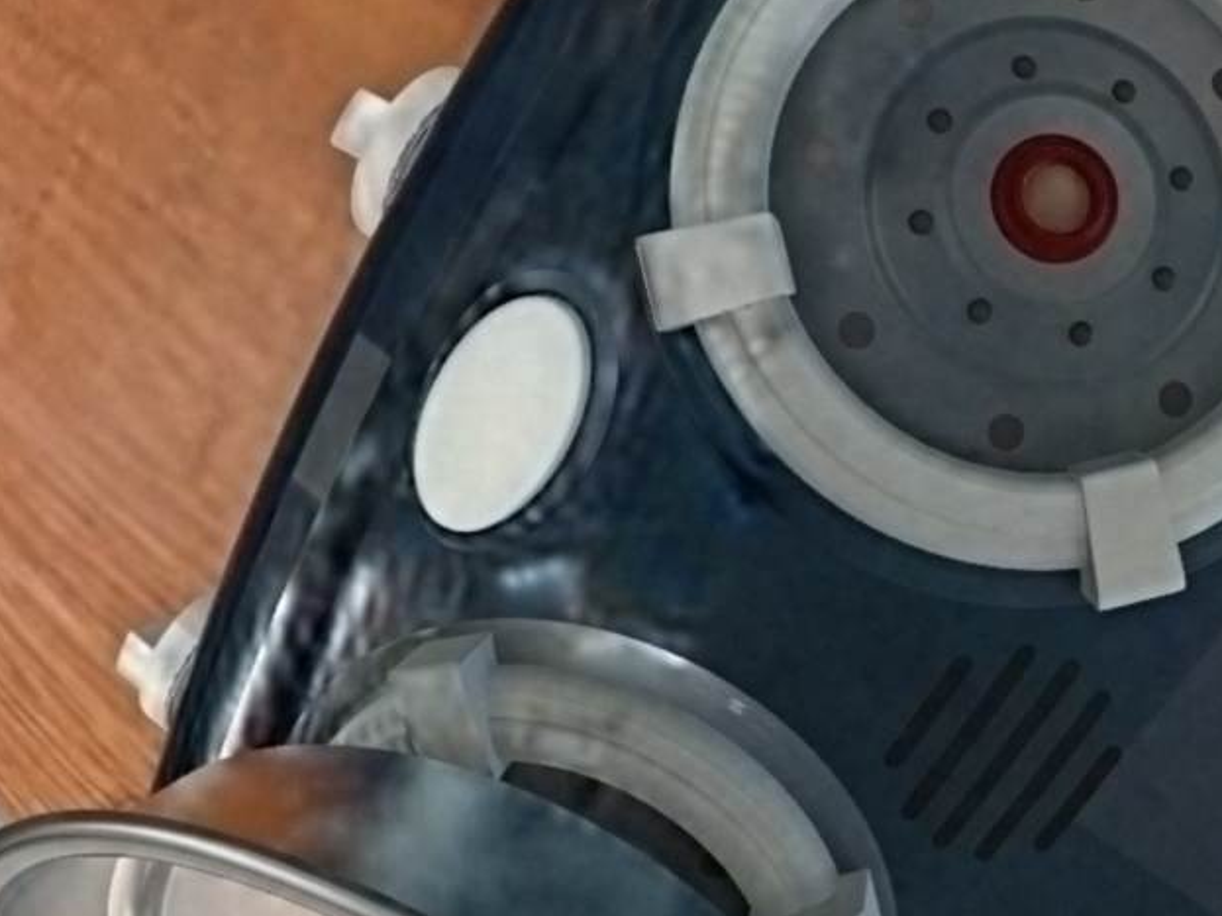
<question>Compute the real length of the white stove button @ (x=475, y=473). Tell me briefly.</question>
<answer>Probably 30 millimetres.</answer>
